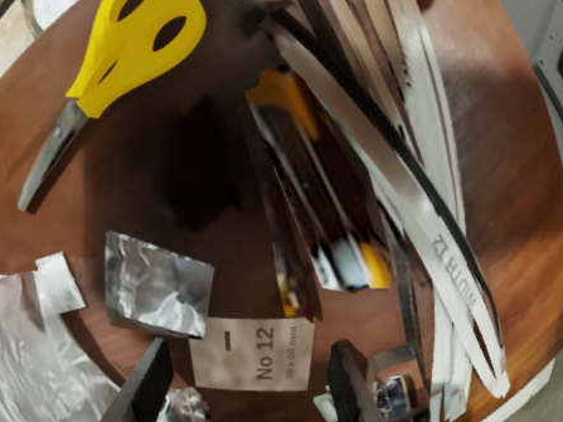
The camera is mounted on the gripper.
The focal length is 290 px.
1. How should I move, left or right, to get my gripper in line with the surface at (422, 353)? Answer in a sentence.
The surface at (422, 353) is positioned to the gripper's right.
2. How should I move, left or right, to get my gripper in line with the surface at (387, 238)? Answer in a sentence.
The surface at (387, 238) is positioned to the gripper's right.
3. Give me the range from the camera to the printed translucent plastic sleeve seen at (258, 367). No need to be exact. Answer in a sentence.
The camera sees the printed translucent plastic sleeve seen at (258, 367) at a depth of 12 centimetres.
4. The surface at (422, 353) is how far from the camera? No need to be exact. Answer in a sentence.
The camera is separated from the surface at (422, 353) by 12 centimetres.
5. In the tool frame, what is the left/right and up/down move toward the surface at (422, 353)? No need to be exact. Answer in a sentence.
Aligning the claw with the surface at (422, 353) in the gripper frame takes 10 centimetres right and 1 centimetre down.
